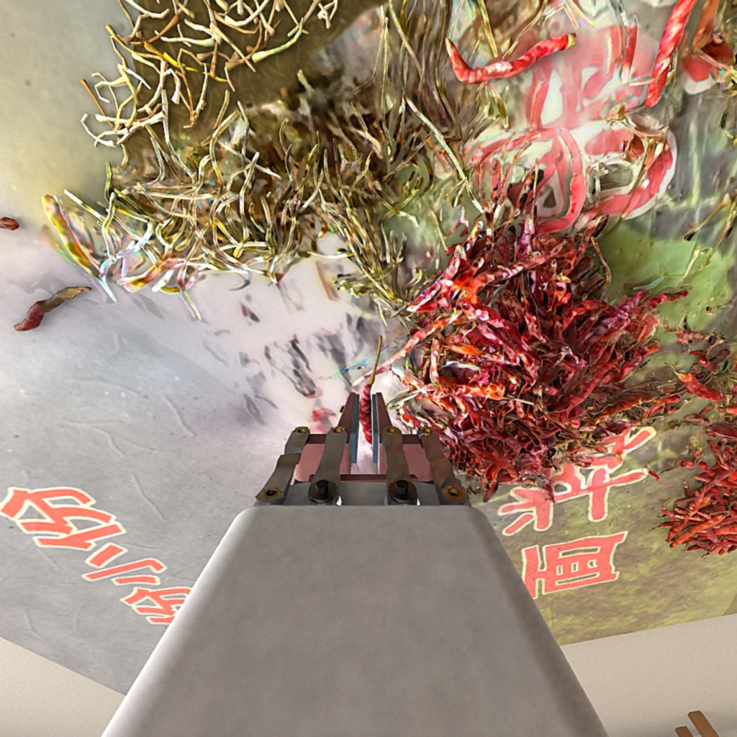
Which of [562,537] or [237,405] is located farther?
[562,537]

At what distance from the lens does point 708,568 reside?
1.806 ft

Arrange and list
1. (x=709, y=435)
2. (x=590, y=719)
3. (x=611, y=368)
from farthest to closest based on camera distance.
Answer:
(x=709, y=435) > (x=611, y=368) > (x=590, y=719)

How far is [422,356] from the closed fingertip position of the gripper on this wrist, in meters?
0.112

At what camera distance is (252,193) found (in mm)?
223

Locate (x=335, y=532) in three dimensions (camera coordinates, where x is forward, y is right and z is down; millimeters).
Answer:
(79, -9, 46)

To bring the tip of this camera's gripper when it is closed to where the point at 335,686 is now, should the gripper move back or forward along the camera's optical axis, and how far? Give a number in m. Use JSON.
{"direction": "back", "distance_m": 0.163}

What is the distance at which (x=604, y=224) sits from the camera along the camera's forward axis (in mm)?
250

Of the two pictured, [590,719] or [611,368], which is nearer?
[590,719]

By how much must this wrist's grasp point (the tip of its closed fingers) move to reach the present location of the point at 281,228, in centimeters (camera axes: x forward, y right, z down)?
(2.1, -6.9, -14.3)

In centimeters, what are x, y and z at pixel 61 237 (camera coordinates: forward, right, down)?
(23.0, -24.9, -10.6)

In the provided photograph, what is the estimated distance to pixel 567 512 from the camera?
17.33 inches

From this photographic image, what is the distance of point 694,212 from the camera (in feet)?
0.833

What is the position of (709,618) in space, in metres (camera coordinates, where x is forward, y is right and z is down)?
(0.678, 0.816, 0.599)

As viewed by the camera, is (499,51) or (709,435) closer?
(499,51)

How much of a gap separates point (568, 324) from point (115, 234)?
1.343ft

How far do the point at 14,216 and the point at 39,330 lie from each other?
0.332ft

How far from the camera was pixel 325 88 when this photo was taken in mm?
196

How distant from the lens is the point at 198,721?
4.4 cm

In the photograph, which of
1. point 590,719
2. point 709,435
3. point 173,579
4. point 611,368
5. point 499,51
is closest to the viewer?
point 590,719

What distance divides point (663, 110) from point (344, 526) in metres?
0.364

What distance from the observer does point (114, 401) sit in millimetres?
313

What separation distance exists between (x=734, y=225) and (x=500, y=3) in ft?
0.929

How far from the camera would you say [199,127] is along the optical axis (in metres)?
0.203

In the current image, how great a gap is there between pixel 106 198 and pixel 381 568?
0.311 m

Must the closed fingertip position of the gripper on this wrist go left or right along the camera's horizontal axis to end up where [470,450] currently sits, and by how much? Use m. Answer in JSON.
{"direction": "right", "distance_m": 0.122}

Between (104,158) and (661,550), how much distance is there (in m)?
0.923
